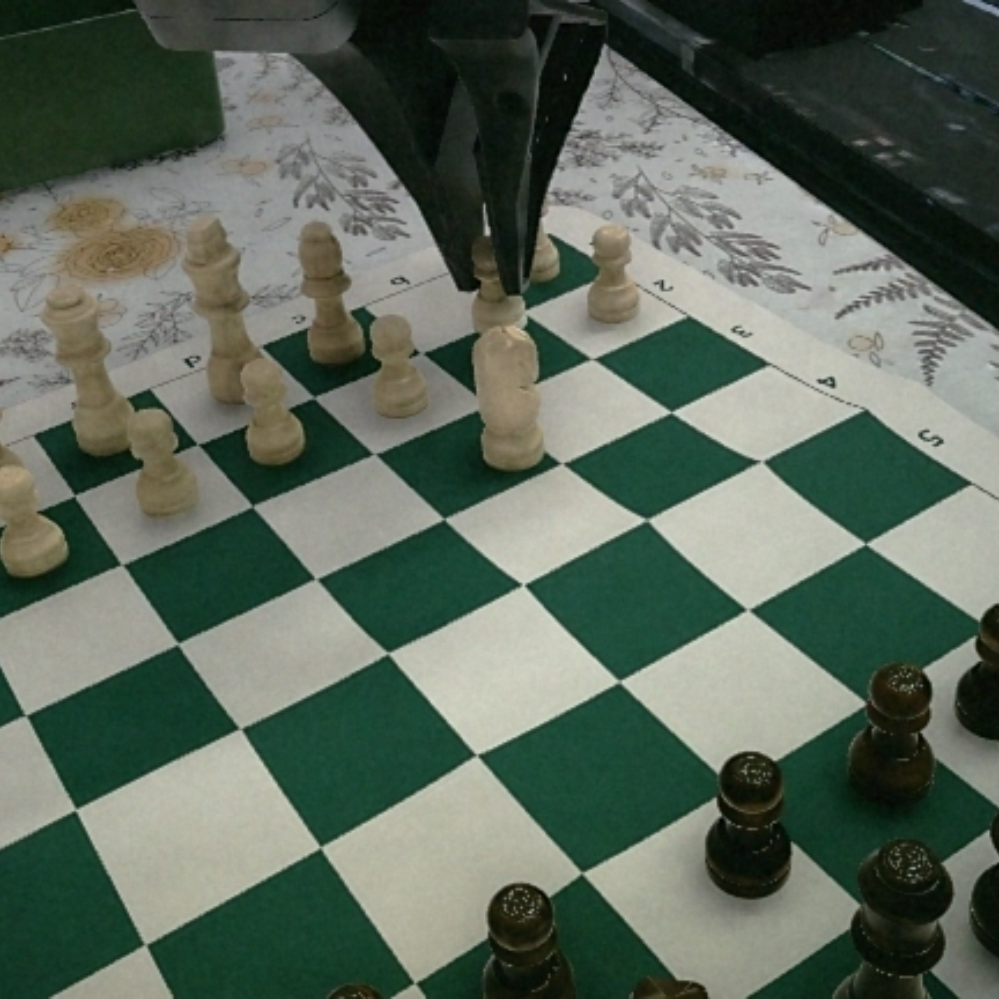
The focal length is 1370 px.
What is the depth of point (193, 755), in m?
0.291
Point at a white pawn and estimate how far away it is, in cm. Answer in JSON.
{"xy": [26, 560], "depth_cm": 34.3}
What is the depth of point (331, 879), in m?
0.265
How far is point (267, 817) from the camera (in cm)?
27.9
